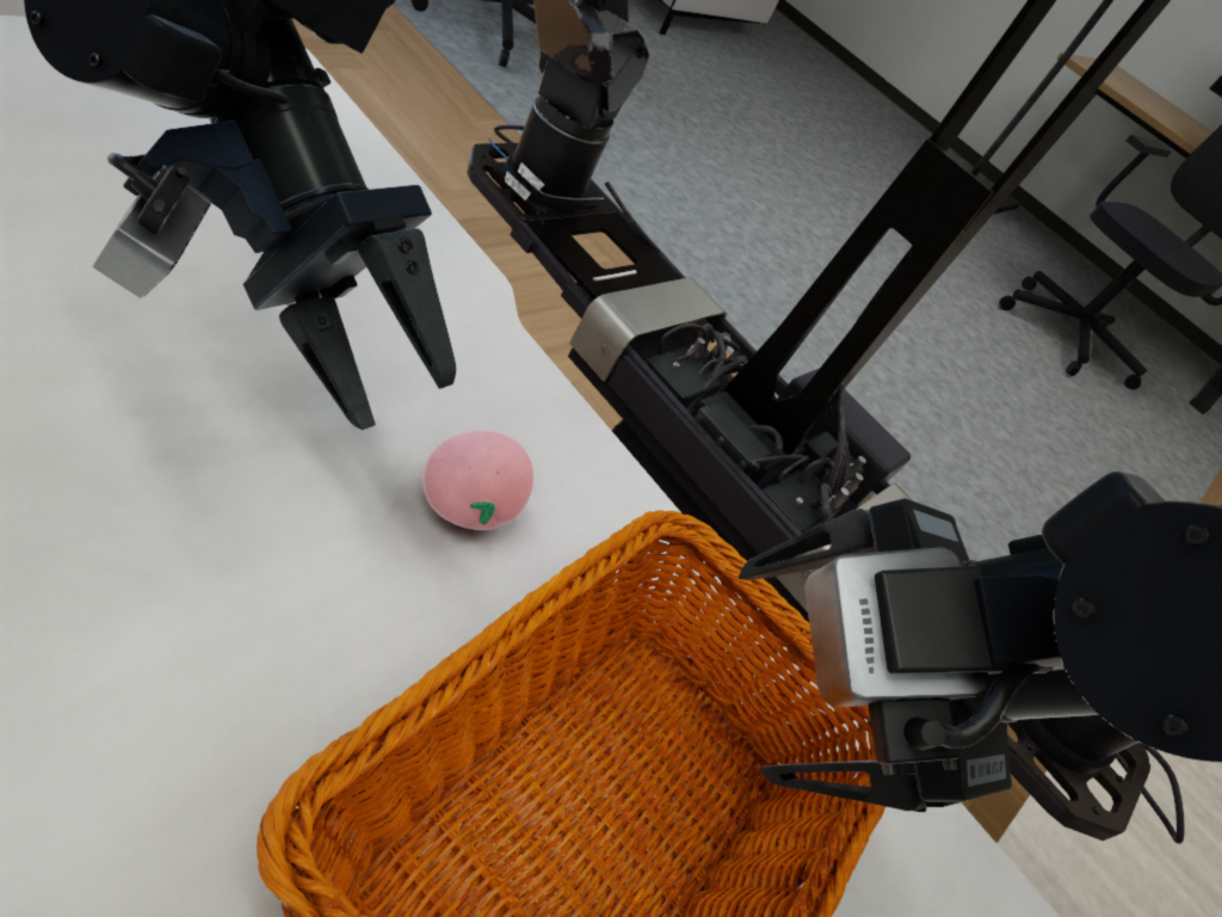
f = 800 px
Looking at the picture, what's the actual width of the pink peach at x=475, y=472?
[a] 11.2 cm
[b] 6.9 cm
[b] 6.9 cm
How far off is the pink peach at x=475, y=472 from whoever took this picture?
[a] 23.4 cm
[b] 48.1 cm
[b] 48.1 cm
